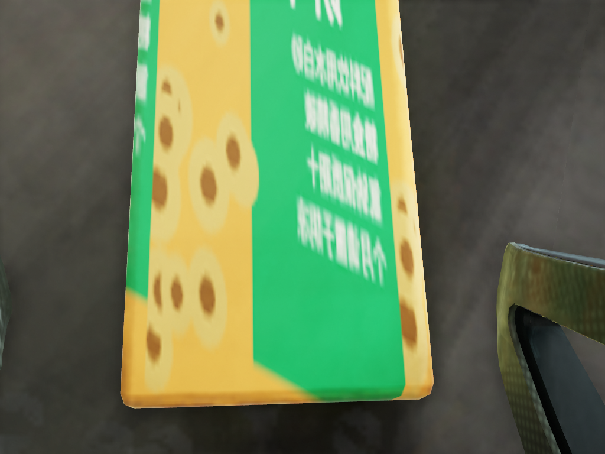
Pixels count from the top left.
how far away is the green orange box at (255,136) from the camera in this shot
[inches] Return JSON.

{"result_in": 3.8}

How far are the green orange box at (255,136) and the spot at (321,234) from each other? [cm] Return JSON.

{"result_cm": 2.2}

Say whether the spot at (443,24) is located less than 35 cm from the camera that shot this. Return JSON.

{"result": true}

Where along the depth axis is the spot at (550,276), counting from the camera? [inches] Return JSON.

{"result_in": 3.0}

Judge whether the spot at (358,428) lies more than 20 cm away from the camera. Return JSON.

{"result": false}

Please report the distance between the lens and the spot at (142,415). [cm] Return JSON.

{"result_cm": 12.6}

